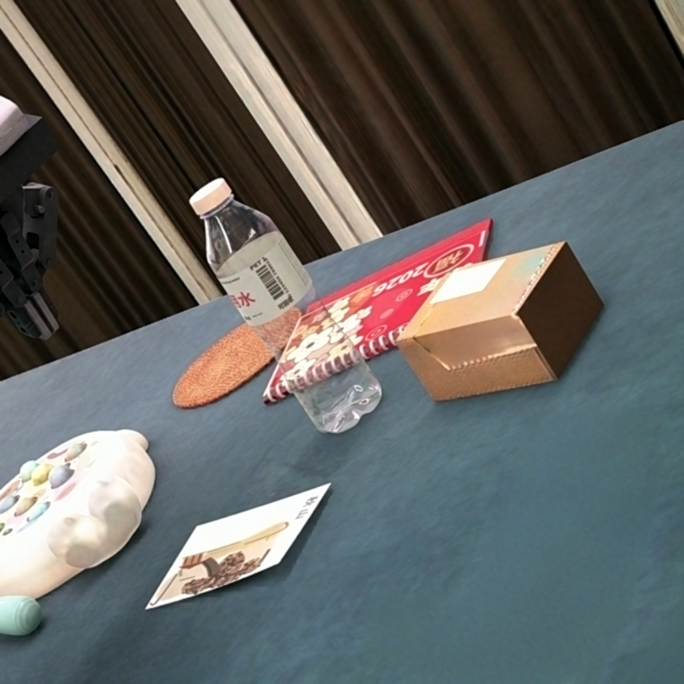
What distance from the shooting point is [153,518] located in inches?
44.08

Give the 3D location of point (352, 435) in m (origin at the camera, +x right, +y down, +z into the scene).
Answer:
(0.008, 0.072, 1.028)

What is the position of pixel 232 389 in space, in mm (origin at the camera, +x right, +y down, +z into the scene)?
(-104, 46, 1261)

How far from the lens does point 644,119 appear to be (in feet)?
5.74

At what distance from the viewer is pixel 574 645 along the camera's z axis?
0.67m

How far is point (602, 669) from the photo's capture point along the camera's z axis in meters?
0.64

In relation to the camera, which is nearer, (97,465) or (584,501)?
(584,501)

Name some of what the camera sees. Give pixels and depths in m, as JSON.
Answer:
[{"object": "clear water bottle", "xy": [351, 393], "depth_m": 1.027}, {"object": "brown cardboard box", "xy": [494, 305], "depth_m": 0.922}, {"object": "brown round woven coaster", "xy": [237, 357], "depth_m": 1.325}, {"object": "white picture card", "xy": [234, 542], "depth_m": 0.982}]

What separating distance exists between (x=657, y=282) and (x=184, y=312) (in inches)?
30.29

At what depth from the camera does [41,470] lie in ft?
3.94

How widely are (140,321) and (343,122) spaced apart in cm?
63.1

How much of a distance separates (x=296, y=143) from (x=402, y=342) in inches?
30.37

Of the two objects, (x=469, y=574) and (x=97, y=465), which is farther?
(x=97, y=465)

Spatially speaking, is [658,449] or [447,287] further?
[447,287]

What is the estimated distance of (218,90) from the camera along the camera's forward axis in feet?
5.65

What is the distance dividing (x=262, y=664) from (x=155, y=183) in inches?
52.06

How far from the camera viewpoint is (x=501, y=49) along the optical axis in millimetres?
1690

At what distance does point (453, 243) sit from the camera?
1.24m
